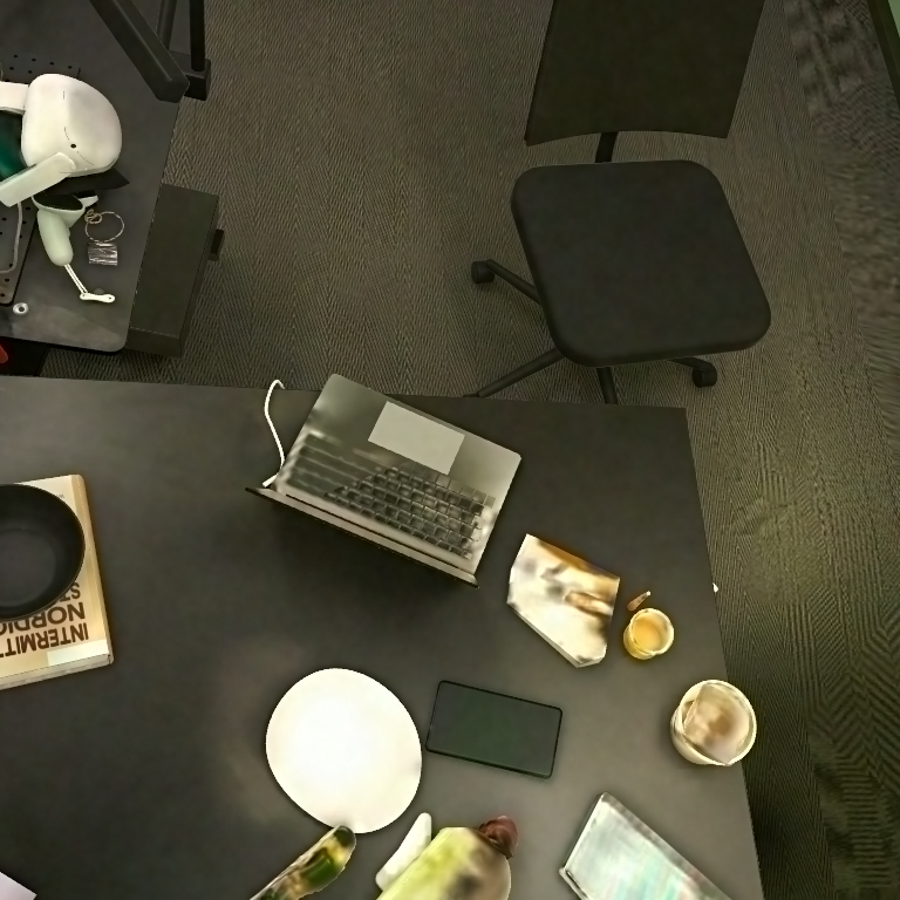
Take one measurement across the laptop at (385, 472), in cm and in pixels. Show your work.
Actual size ≈ 30.5 cm
Opposite edges: (297, 435), (496, 519)
Size in the image = √((496 - 297)² + (519 - 435)²) = 216 px
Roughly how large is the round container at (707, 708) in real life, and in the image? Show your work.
Actual size ≈ 11.7 cm
Opposite edges: (696, 763), (734, 686)
Size in the image = √((734 - 696)² + (763 - 686)²) = 86 px
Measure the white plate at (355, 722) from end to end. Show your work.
Actual size ≈ 21.2 cm
Opposite edges: (287, 691), (405, 809)
Size in the image = √((405 - 287)² + (809 - 691)²) = 167 px
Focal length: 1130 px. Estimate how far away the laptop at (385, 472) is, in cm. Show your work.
Distance from the camera = focal length × actual size / size in the image = 1130 × 30.5 / 216 = 159.6 cm
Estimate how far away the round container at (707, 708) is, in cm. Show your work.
Distance from the camera = focal length × actual size / size in the image = 1130 × 11.7 / 86 = 153.7 cm
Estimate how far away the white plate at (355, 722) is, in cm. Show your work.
Distance from the camera = focal length × actual size / size in the image = 1130 × 21.2 / 167 = 143.4 cm
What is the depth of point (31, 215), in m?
1.600
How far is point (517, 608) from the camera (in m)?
1.585
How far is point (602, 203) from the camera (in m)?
2.312
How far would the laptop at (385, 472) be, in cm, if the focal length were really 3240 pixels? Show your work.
Distance from the camera = focal length × actual size / size in the image = 3240 × 30.5 / 216 = 457.5 cm
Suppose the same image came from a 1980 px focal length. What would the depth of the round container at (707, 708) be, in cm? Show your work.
Distance from the camera = focal length × actual size / size in the image = 1980 × 11.7 / 86 = 269.4 cm
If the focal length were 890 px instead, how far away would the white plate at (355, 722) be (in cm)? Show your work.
Distance from the camera = focal length × actual size / size in the image = 890 × 21.2 / 167 = 113.0 cm
